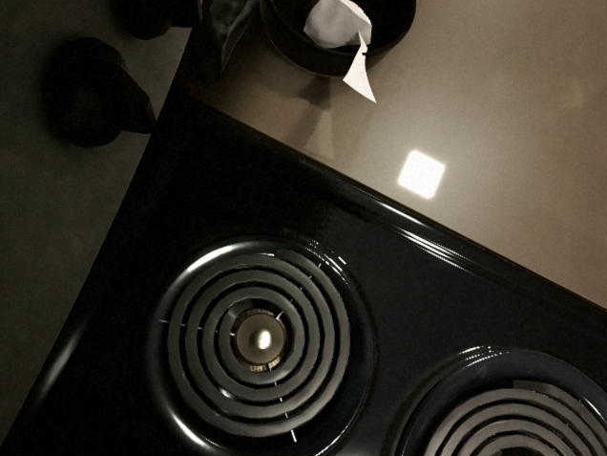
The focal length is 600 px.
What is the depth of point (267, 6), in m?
0.513
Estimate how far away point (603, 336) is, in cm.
53.6
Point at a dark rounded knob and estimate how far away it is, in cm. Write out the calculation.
Position in the image: (110, 97)
Endpoints: (83, 37), (110, 142)
Apparent size = sqrt((110 - 83)^2 + (142 - 37)^2) = 108 px
Real size ≈ 5.0 cm
Depth = focal length * real size / apparent size = 600 * 5.0 / 108 = 27.8 cm
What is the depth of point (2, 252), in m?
0.262
